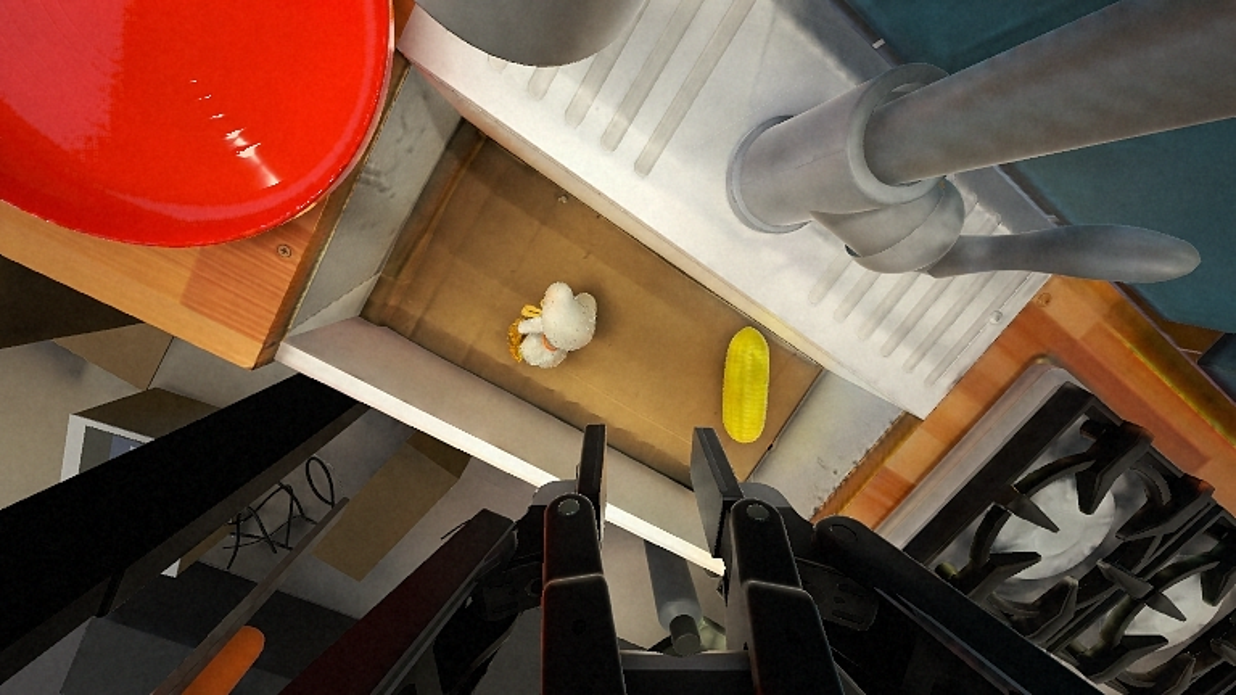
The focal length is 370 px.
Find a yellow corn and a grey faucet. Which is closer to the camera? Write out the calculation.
Yellow corn: pixel (741, 391), depth ~ 27.2 cm
Grey faucet: pixel (1011, 118), depth ~ 6.9 cm
Compare the depths: 6.9 < 27.2
Closer: grey faucet
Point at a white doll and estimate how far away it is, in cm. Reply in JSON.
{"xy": [556, 328], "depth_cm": 23.2}
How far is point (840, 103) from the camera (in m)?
0.108
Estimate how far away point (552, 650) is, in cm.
5.6
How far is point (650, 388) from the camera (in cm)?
29.2
